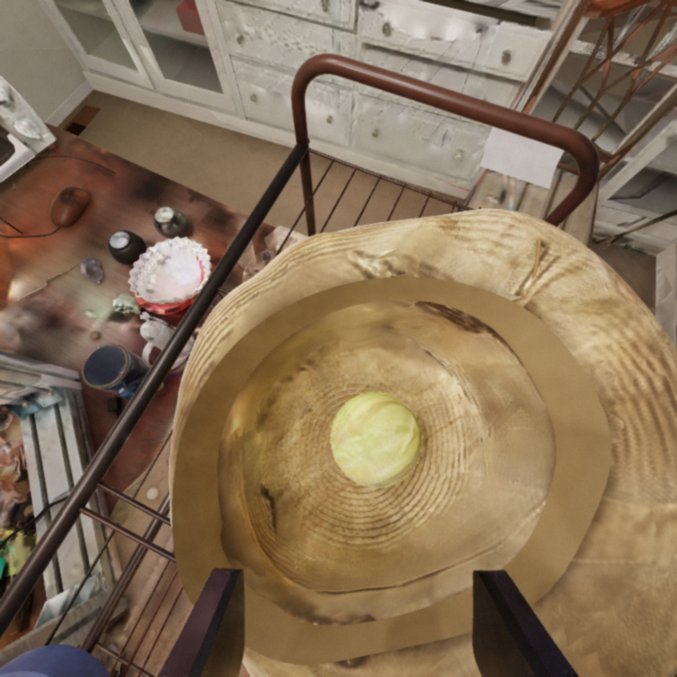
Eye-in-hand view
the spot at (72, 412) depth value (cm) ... 52.3
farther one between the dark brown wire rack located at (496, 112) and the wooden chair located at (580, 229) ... wooden chair
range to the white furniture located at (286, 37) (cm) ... 131.6
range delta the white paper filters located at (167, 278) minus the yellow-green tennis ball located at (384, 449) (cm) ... 44.1
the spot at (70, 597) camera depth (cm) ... 42.3
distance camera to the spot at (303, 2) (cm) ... 116.5
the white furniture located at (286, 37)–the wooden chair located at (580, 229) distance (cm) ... 146.2
